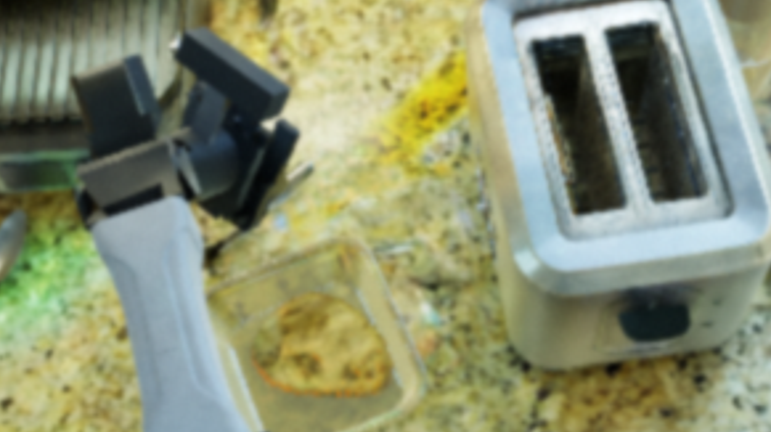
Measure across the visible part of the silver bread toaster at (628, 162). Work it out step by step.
True size ~ 20.6 cm
Edge pixels: (479, 189), (762, 139)
Size in the image = sqrt((762 - 479)**2 + (189 - 139)**2) = 287 px
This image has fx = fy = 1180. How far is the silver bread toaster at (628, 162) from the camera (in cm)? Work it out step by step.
Distance = focal length * true size / size in the image = 1180 * 20.6 / 287 = 84.7 cm
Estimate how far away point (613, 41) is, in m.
0.906
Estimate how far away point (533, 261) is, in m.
0.803
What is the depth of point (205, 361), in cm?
69.9
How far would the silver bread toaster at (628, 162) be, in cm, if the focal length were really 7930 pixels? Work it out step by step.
Distance = focal length * true size / size in the image = 7930 * 20.6 / 287 = 569.2 cm
